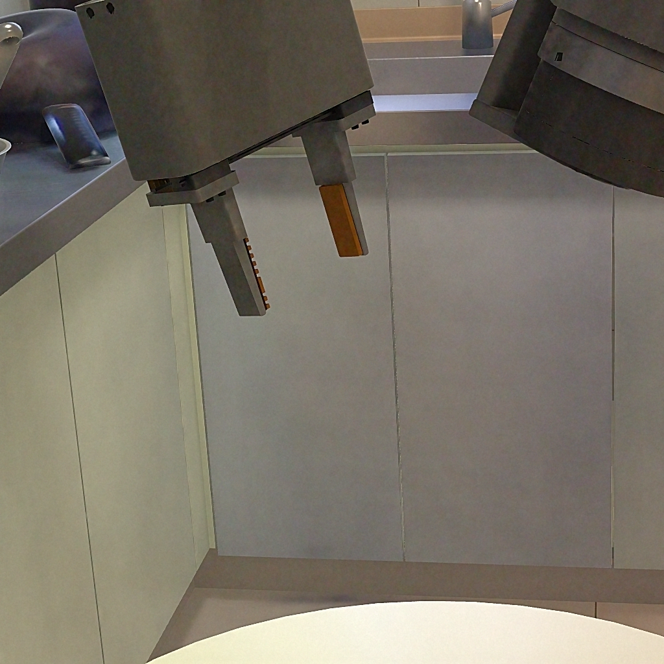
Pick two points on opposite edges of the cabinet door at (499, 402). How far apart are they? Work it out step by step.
Real span ≈ 59.4 cm
Endpoints: (499, 150), (499, 564)
Apparent span = 564 − 150 = 414 px
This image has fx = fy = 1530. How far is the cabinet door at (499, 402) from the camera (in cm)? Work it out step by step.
Distance from the camera = focal length × real span / apparent span = 1530 × 59.4 / 414 = 219.5 cm
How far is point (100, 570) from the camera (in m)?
1.776
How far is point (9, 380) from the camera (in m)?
1.508
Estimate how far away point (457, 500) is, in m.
2.150
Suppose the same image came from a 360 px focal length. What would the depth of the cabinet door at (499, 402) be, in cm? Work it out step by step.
Distance from the camera = focal length × real span / apparent span = 360 × 59.4 / 414 = 51.7 cm
